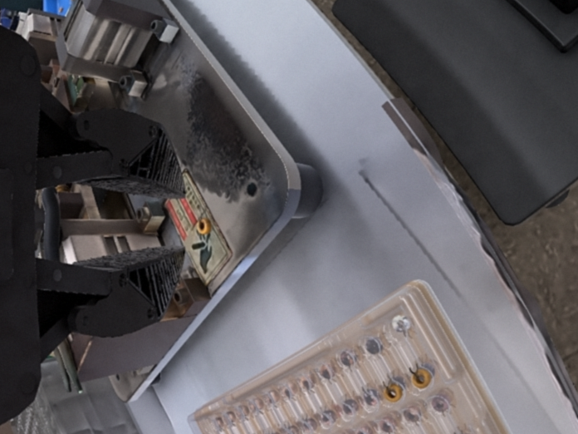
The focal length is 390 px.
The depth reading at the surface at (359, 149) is 22.4 centimeters.
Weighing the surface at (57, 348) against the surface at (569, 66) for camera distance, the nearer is the surface at (57, 348).
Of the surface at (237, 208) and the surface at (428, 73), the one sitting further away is the surface at (428, 73).
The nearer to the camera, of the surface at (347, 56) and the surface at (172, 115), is the surface at (347, 56).
